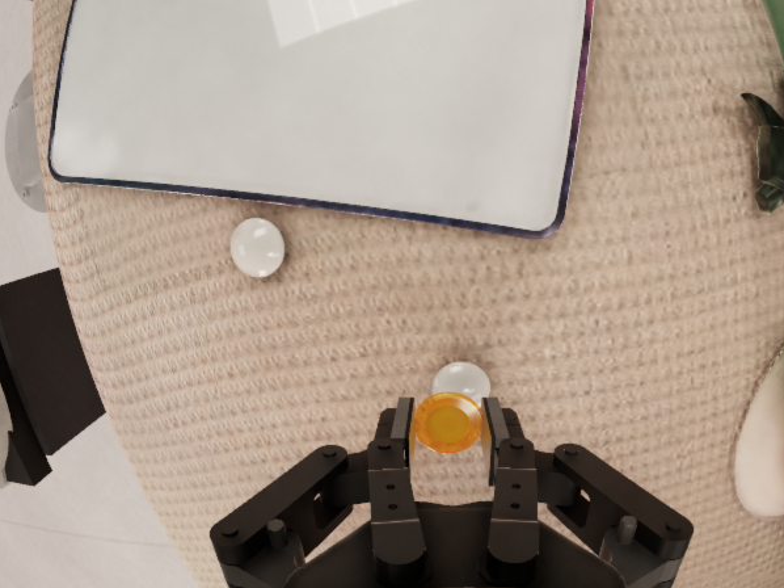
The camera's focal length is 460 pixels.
Before grasping the whitish domed disc near (261, 243), what lateral and vertical alignment move is needed?
left: 8.8 cm, up: 7.3 cm
How far must I push the gripper forward so the fingertips line up with the whitish domed disc near (261, 243)?
approximately 3.4 cm
